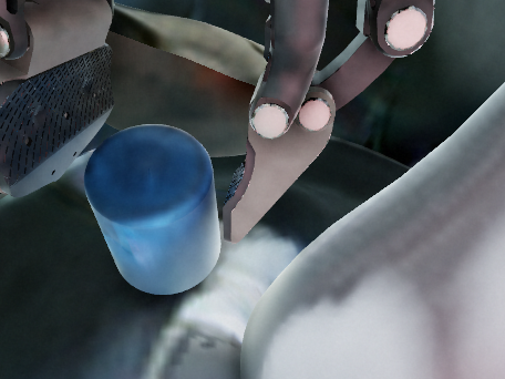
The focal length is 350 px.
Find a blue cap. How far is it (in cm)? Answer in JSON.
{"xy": [175, 236], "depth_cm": 10.9}
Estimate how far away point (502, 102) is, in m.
0.074
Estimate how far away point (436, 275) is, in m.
0.078
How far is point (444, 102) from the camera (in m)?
0.255
